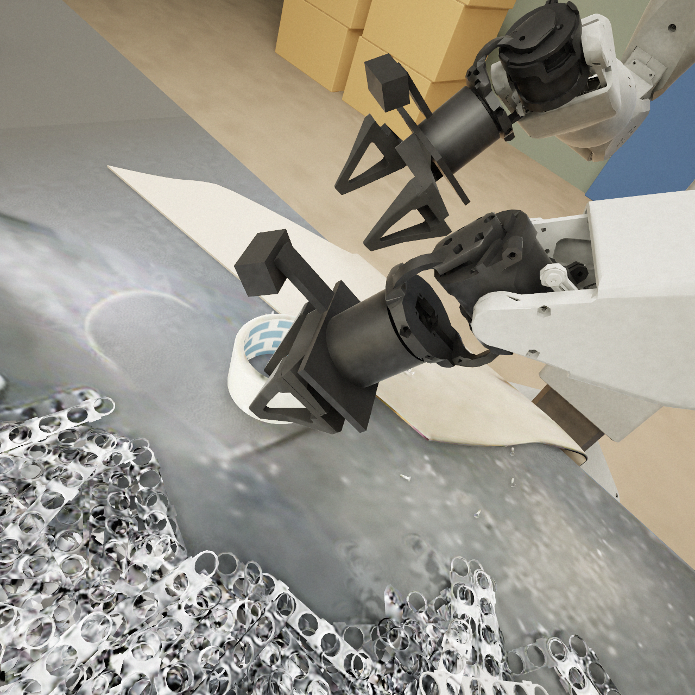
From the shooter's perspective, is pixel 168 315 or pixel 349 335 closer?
pixel 349 335

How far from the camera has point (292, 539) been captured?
40.0 cm

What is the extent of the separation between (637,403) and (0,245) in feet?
2.789

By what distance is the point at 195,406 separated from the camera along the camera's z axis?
0.456 meters

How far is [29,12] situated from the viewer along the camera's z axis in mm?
885

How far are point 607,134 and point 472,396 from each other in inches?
14.93

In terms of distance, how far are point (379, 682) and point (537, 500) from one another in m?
0.232

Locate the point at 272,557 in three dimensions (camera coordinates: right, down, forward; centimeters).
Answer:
(-5.6, 15.8, 38.7)

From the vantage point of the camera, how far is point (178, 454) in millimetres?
420

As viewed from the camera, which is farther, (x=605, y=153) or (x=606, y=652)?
(x=605, y=153)

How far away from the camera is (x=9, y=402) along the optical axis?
409 mm

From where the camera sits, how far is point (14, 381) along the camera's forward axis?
422 mm

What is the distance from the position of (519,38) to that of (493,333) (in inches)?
11.77

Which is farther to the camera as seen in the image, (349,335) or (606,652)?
(606,652)

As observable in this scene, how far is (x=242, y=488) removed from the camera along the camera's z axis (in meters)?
0.416

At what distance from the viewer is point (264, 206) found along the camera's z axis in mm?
695

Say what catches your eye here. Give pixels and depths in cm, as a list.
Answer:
- strip (456,682): 33.0 cm

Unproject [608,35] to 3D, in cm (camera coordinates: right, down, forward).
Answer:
(24.1, -28.8, 47.4)
